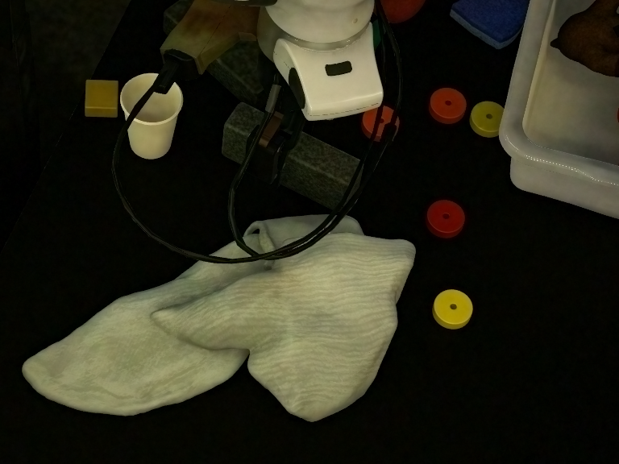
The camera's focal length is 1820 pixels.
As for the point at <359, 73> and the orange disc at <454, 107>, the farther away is the orange disc at <454, 107>.
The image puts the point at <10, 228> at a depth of eight feet.
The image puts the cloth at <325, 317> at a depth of five feet.
